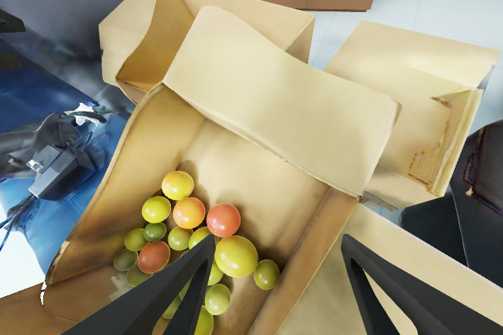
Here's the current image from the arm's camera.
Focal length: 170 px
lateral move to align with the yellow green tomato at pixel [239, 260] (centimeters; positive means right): -5
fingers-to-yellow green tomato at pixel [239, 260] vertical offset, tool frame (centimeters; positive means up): -11
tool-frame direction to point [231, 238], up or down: down
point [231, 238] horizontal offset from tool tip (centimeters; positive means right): -6
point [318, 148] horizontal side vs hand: right
